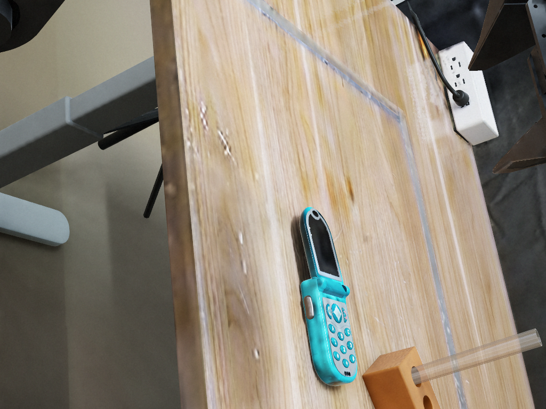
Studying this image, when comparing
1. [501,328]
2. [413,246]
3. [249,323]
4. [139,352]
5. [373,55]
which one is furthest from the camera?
[139,352]

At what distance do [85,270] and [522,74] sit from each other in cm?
97.5

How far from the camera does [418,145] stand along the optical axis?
113.3 centimetres

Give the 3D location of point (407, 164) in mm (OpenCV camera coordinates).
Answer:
(165, -49, 1071)

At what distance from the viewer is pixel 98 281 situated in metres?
1.846

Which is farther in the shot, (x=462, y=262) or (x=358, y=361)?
(x=462, y=262)

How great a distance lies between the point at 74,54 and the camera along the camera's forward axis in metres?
2.028

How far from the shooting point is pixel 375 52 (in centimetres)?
110.7

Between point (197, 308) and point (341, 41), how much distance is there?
0.502 metres

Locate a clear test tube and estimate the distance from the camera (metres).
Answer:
(422,371), 0.782 metres

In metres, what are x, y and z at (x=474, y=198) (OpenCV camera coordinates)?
(0.294, -0.009, 1.270)

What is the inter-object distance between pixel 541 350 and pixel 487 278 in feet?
0.417

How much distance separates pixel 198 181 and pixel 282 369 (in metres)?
0.160

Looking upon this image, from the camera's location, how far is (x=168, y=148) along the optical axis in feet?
2.207

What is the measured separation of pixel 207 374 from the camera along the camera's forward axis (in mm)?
594

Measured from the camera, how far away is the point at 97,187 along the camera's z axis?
6.372ft

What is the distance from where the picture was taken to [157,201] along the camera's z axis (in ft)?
6.937

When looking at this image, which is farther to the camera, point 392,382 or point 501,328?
point 501,328

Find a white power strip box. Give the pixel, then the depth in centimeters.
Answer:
(467, 94), 128.8 centimeters

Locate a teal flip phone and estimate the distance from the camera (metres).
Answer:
[321,335], 0.716 metres
